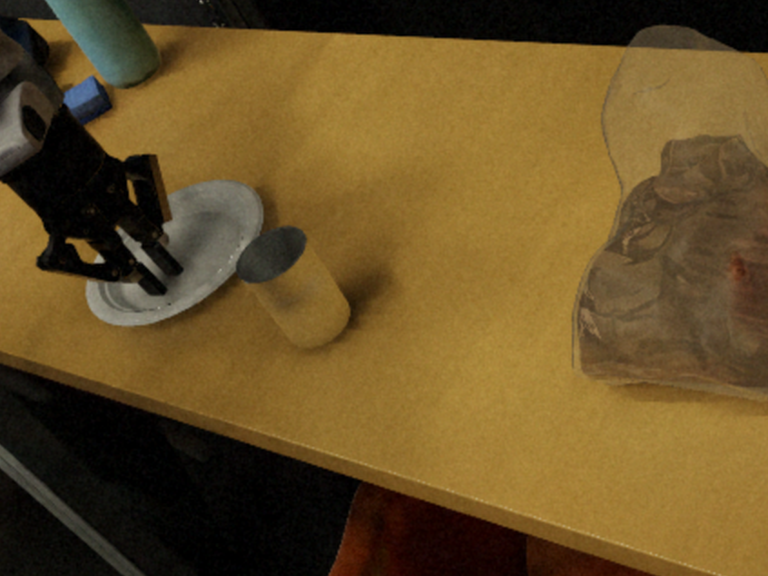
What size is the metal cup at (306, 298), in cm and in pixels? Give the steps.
Actual size ~ 9.7 cm
Endpoints: (257, 238), (337, 335)
Size in pixels = sqrt((337 - 257)**2 + (335 - 238)**2) = 126 px
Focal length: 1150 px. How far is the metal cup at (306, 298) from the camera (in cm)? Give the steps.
Depth = focal length * actual size / size in pixels = 1150 * 9.7 / 126 = 88.5 cm
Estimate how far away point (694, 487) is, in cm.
70.2
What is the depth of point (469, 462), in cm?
77.2
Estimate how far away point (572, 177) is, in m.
0.945
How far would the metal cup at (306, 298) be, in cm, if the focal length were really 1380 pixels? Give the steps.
Depth = focal length * actual size / size in pixels = 1380 * 9.7 / 126 = 106.2 cm
